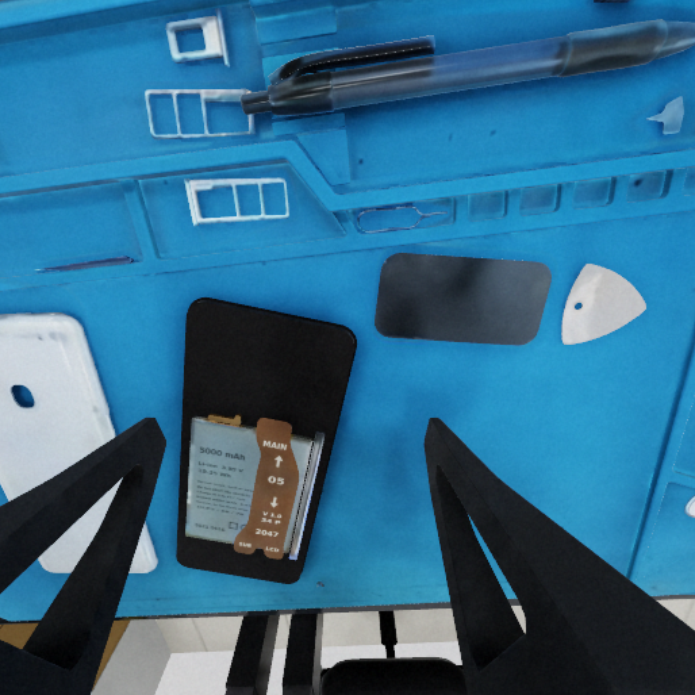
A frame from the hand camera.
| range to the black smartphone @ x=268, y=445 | 16.0 cm. |
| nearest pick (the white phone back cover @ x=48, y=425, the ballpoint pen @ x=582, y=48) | The ballpoint pen. |
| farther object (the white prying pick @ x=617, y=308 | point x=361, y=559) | Point x=361, y=559. |
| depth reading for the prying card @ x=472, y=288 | 14.1 cm. |
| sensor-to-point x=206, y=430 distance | 15.7 cm. |
